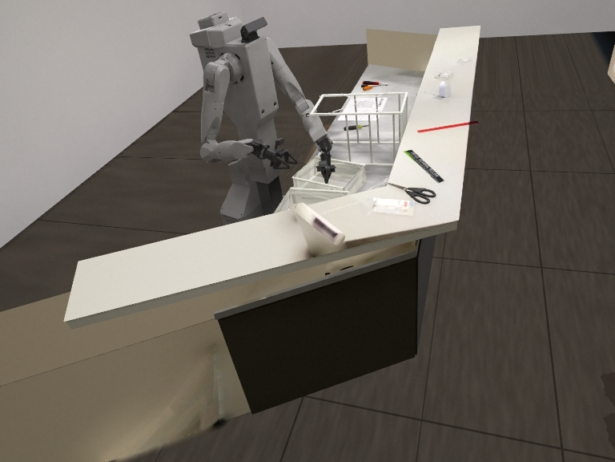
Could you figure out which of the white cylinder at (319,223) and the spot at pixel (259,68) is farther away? spot at pixel (259,68)
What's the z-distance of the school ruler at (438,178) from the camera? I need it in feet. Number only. 6.3
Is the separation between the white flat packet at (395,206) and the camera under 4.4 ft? no
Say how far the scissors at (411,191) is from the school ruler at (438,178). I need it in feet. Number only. 0.5
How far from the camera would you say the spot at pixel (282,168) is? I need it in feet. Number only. 7.4
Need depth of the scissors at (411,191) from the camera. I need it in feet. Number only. 6.1
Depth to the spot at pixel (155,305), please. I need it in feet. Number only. 5.3
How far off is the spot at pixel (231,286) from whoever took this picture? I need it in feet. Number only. 5.3
